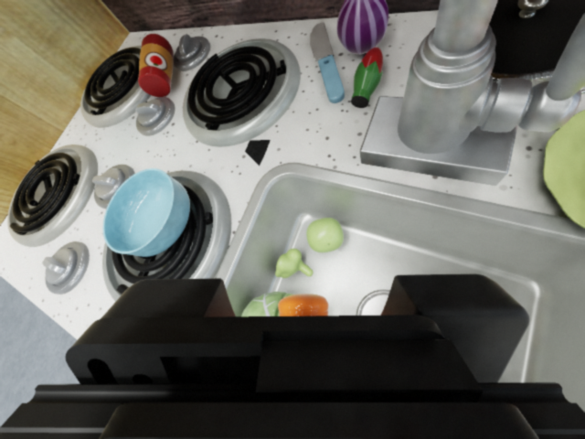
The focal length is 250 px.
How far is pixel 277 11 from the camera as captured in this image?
0.286 m

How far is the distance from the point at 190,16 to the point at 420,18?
28.8 cm

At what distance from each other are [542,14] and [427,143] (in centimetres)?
10.4

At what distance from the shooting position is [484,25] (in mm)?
105

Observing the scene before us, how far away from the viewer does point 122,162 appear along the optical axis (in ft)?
0.984

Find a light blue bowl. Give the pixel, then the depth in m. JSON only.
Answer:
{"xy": [151, 198], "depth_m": 0.230}

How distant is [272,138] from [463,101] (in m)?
0.154

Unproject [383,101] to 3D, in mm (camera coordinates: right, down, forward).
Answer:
(70, -90, 193)

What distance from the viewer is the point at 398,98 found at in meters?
0.190

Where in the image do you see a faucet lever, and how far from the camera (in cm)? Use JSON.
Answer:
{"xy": [549, 108], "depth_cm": 12.4}

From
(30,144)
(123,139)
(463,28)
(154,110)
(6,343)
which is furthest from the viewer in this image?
(6,343)

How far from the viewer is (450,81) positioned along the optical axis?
0.402 ft

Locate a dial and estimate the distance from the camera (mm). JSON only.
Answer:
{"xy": [58, 270], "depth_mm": 245}

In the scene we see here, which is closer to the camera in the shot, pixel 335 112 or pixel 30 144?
pixel 335 112

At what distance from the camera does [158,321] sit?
4.2 cm

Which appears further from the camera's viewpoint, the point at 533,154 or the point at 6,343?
the point at 6,343

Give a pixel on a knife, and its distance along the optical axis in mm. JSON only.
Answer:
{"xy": [334, 91], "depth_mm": 226}

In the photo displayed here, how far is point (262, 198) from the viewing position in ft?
0.705

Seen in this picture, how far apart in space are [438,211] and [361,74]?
0.126m

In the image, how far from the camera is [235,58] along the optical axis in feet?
0.889

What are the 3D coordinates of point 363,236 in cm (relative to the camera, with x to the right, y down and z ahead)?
(7.0, 1.7, 24.7)
